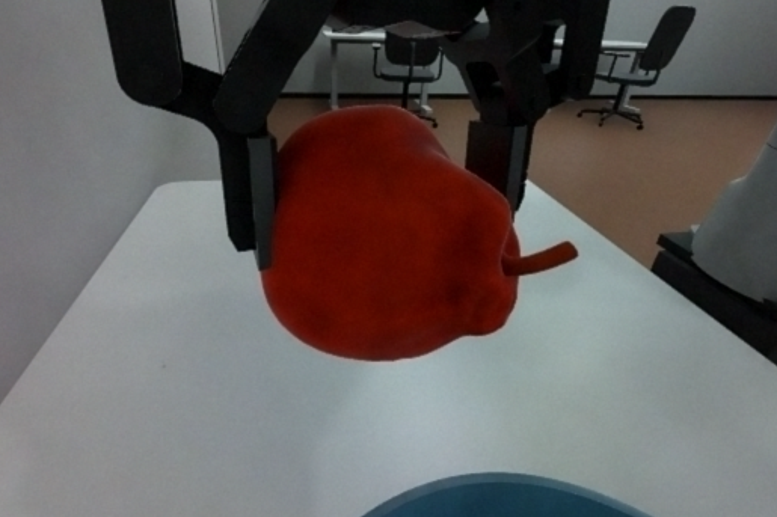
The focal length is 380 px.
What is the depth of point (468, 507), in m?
0.110
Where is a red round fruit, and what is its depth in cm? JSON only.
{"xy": [391, 222], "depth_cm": 9.2}
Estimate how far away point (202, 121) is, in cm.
9.1
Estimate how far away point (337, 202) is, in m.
0.094
